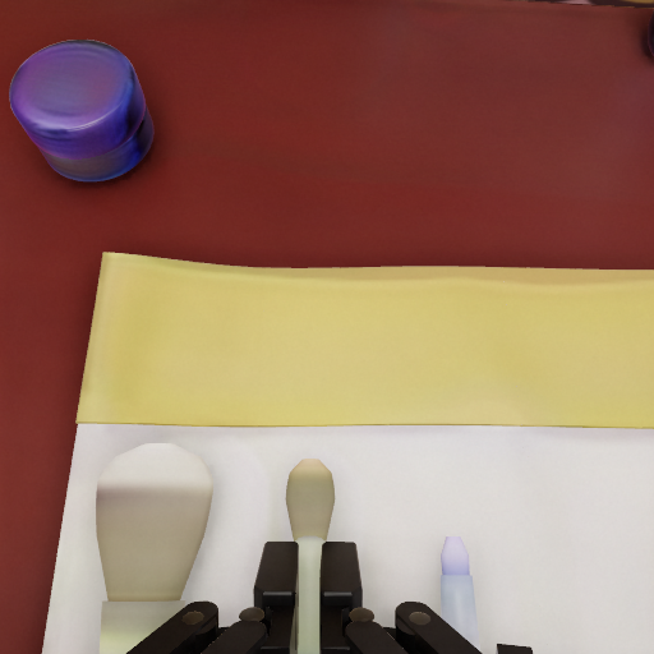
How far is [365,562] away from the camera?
13.6 centimetres

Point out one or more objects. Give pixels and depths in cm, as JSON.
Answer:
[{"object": "large powder brush", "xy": [130, 510], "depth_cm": 13.0}, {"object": "small purple jar", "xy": [84, 166], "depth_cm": 17.4}]

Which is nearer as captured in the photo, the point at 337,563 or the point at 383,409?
the point at 337,563

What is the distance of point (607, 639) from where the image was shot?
0.130m

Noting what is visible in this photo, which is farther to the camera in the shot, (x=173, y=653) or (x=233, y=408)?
(x=233, y=408)

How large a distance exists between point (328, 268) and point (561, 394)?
0.068m

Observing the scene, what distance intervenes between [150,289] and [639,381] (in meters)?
0.128

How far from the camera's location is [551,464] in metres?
0.144

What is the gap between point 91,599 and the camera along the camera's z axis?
5.27 inches

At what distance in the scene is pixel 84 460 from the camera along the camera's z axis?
0.146m

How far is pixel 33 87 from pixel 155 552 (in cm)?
12.8

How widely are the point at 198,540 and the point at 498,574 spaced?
6.7cm

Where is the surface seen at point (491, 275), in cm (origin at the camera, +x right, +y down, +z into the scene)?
(4.4, -1.4, 16.3)

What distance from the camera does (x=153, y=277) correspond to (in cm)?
16.2

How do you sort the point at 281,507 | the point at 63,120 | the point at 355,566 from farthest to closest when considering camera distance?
the point at 63,120 → the point at 281,507 → the point at 355,566

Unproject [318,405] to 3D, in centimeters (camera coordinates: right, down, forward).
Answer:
(-0.2, 1.9, 14.9)

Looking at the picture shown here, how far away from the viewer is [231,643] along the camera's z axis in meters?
0.099

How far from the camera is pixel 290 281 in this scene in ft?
0.538
